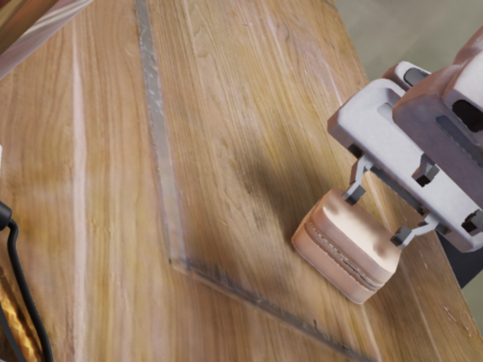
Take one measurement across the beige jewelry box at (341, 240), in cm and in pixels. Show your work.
Real size ≈ 10.5 cm
Edge pixels: (309, 211), (386, 281)
Size in pixels = √((386 − 309)² + (281 − 211)²) = 104 px
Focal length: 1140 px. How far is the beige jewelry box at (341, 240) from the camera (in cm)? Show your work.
Depth = focal length × real size / size in pixels = 1140 × 10.5 / 104 = 115.1 cm
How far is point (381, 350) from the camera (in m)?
1.107
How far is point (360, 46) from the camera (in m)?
2.317
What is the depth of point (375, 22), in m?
2.292
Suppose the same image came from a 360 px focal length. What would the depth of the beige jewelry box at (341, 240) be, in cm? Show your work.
Depth = focal length × real size / size in pixels = 360 × 10.5 / 104 = 36.3 cm
